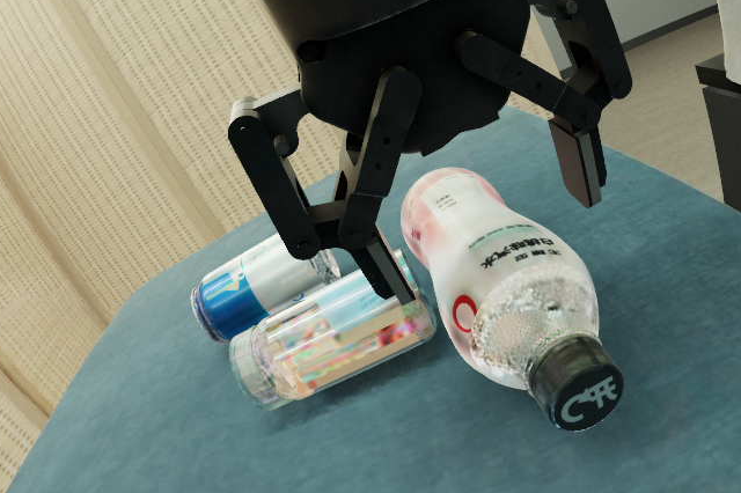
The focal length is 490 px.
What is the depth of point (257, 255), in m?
0.37
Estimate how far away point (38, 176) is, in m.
1.16
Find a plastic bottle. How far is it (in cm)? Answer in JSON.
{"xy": [453, 214], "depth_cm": 24.4}
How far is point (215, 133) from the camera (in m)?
1.09
